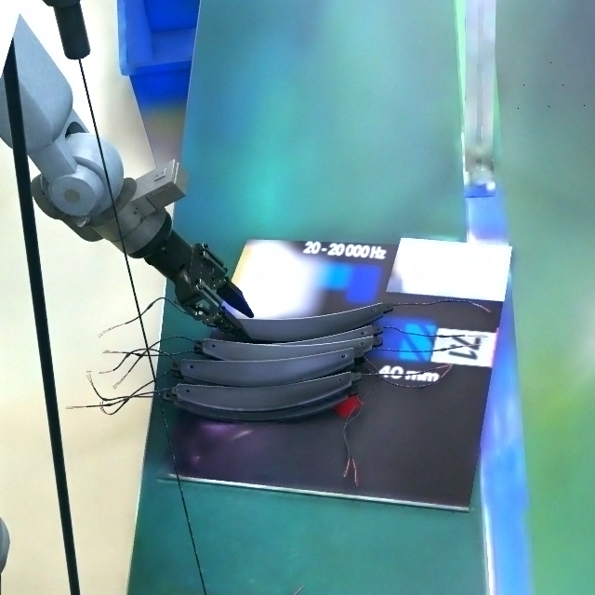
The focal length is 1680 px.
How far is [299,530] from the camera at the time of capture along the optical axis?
196.5 cm

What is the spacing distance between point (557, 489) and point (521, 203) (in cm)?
53.1

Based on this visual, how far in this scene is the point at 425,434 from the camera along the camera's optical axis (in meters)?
2.053

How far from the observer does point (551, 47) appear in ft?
8.677

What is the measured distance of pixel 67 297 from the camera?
3.456 meters

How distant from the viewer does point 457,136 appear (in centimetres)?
249.6

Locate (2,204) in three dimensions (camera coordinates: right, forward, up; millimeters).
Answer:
(-649, 3703, 205)

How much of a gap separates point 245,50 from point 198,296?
0.796 meters

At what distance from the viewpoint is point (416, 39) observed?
2.692 m

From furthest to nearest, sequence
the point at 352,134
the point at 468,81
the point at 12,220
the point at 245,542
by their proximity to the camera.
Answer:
the point at 12,220
the point at 352,134
the point at 468,81
the point at 245,542

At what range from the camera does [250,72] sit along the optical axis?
8.732ft

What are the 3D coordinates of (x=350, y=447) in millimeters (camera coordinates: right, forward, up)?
(64, 2048, -183)

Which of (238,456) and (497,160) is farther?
(497,160)

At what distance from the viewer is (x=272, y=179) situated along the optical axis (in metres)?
2.456

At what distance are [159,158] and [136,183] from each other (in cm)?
172.1

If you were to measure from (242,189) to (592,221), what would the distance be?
0.505 meters

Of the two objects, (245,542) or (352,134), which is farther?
(352,134)
